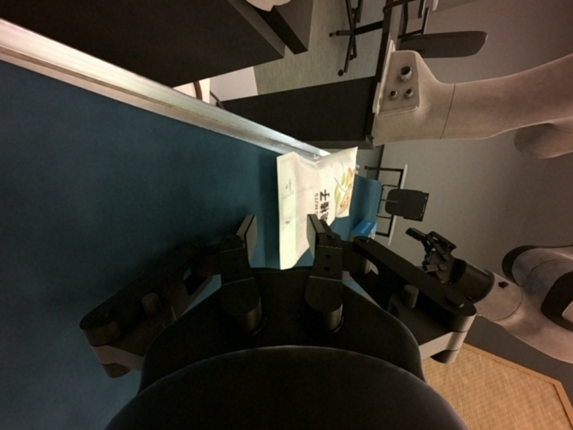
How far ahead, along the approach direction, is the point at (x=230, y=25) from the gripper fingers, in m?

About 0.029 meters, forward only.

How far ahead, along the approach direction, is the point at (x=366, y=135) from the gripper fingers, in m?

About 0.337 meters, forward only.

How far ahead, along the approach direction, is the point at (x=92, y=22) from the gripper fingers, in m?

About 0.046 meters, forward only.

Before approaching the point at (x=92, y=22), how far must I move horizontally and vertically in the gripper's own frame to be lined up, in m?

To center the point at (x=92, y=22) on the tool axis, the gripper moves 0.138 meters left and 0.147 meters up.

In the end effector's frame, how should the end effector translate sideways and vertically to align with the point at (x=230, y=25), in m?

Move the gripper 0.034 meters left and 0.139 meters up.

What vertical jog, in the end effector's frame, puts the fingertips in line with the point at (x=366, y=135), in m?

It's 0.076 meters up.

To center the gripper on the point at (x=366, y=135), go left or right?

For the point at (x=366, y=135), it's right.

